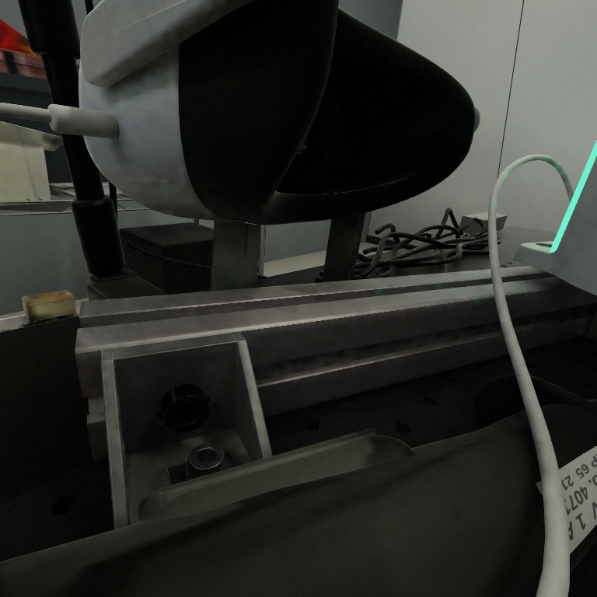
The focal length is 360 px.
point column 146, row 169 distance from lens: 127 mm
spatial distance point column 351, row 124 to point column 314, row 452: 236 mm
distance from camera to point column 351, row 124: 255 mm
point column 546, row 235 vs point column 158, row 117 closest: Point column 158, row 117
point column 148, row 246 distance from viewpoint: 1233 mm
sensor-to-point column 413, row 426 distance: 142 mm
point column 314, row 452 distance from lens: 85 mm
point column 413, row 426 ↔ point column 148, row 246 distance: 1248 mm
